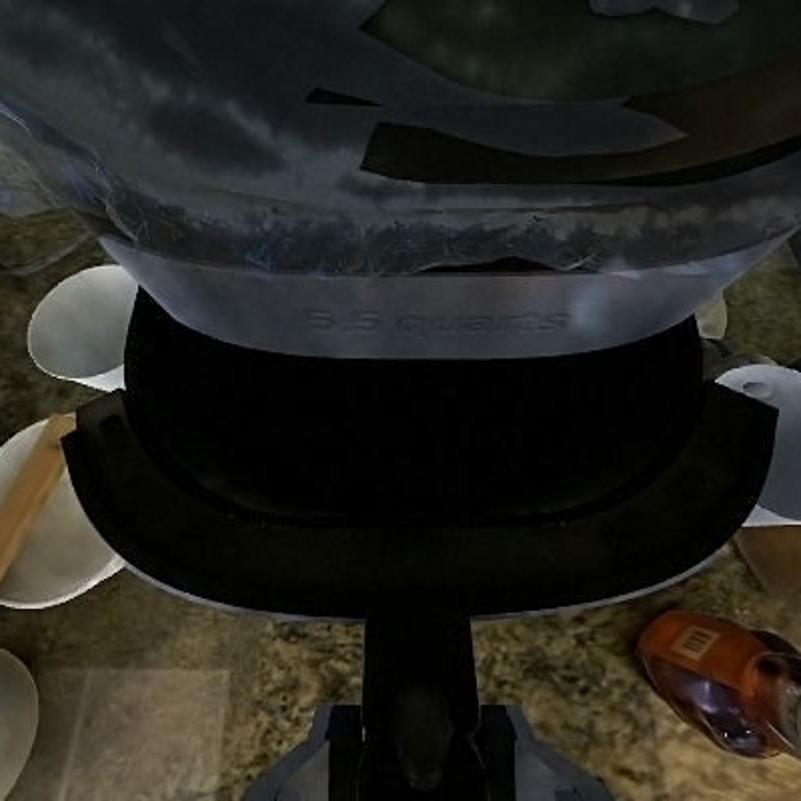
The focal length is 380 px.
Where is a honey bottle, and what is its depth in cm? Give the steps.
Position in the image: (749, 687)
Edge pixels: (741, 756), (786, 642)
Size in the image = √((786 - 741)² + (756 - 642)²) = 123 px
Real size ≈ 6.4 cm
Distance from the camera = focal length × real size / size in the image = 380 × 6.4 / 123 = 19.8 cm
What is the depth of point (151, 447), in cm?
14.7
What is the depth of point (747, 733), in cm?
19.5
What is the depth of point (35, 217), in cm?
42.8
